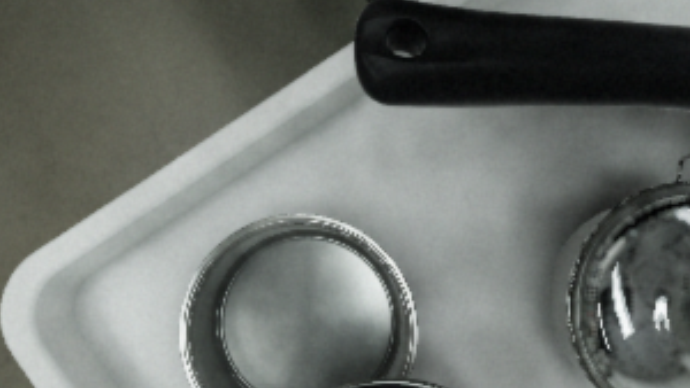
**Which is the closer of the two, point (63, 120) or point (217, 283)?
[A] point (63, 120)
[B] point (217, 283)**
[B]

**Which is the closer of the two, the silver pot at (562, 278) or point (686, 35)?
[A] point (686, 35)
[B] the silver pot at (562, 278)**
[A]

**Which is the closer of the two, point (297, 28) or point (594, 109)?
[A] point (297, 28)
[B] point (594, 109)**
[B]

